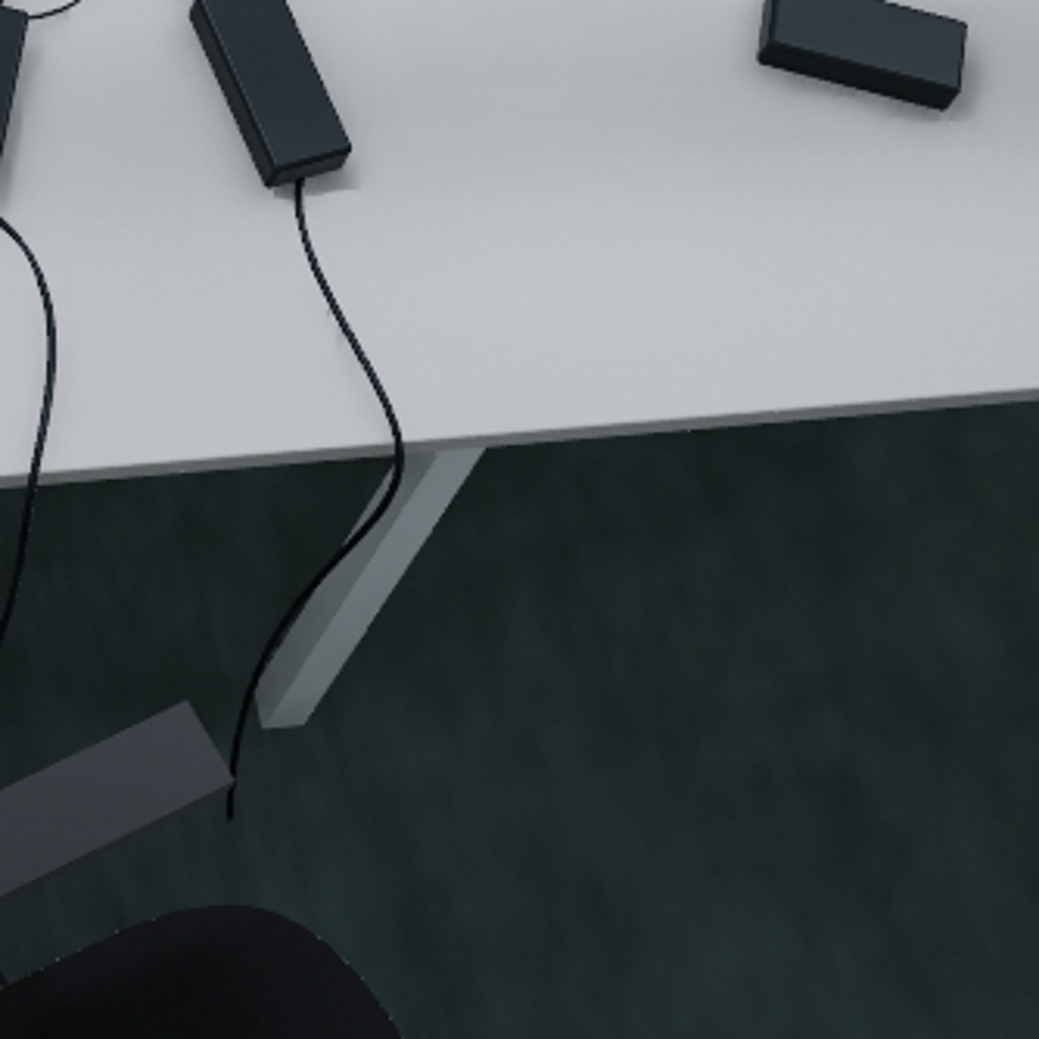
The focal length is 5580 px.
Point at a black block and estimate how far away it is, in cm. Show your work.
Location: (869, 41)
Endpoints: (762, 17), (961, 68)
Apparent size = sqrt((961 - 762)**2 + (68 - 17)**2) = 205 px
Actual size ~ 16.3 cm
Depth = focal length * actual size / apparent size = 5580 * 16.3 / 205 = 443.7 cm
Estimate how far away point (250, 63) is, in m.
4.244
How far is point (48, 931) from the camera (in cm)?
472.2
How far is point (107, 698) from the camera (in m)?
4.824
